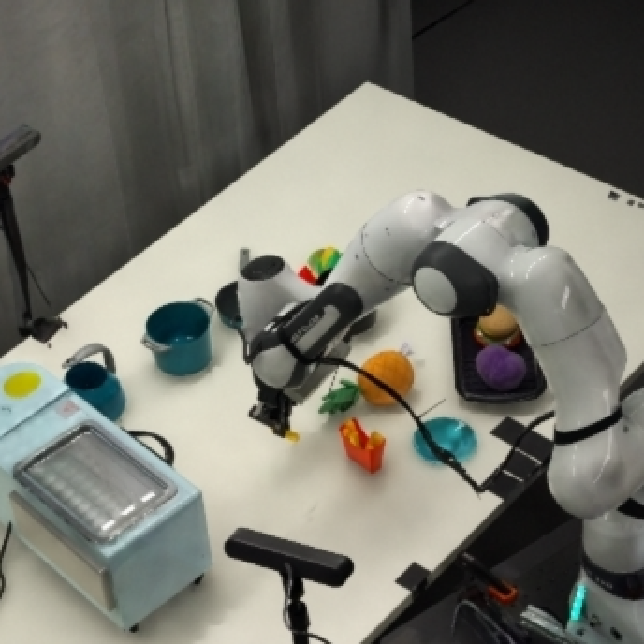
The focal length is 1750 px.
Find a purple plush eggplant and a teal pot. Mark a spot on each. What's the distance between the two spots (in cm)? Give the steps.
Purple plush eggplant: at (498, 360), depth: about 294.9 cm
Teal pot: at (171, 334), depth: about 314.0 cm
Gap across the image: about 56.4 cm
Depth gap = 314.0 - 294.9 = 19.1 cm
Distance = sqrt(gap across the image^2 + depth gap^2) = sqrt(56.4^2 + 19.1^2) = 59.5 cm
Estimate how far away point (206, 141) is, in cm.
364.0
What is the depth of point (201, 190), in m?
3.65
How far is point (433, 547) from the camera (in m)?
2.75
